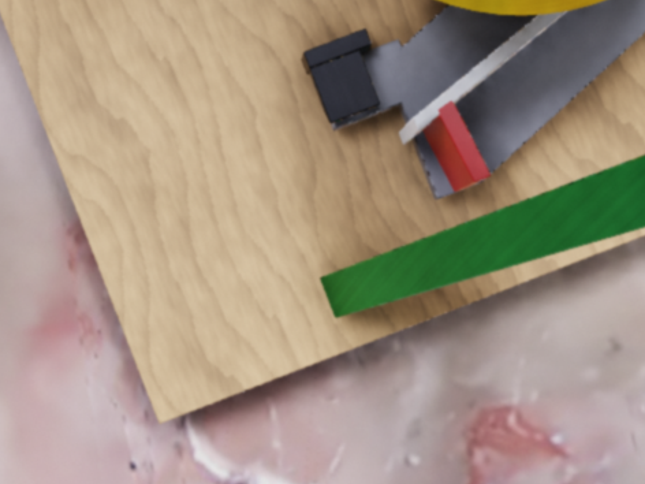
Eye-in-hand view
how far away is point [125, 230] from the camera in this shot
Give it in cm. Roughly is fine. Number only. 26
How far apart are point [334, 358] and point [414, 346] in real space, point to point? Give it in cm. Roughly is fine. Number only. 2
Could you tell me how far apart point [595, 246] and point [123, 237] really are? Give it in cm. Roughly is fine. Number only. 11
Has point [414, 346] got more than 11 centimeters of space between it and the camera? Yes.
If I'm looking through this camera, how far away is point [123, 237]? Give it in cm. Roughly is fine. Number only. 26
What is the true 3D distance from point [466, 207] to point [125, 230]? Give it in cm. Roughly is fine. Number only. 8
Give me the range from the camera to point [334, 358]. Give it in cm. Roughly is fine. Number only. 27
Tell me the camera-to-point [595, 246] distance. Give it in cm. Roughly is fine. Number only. 27
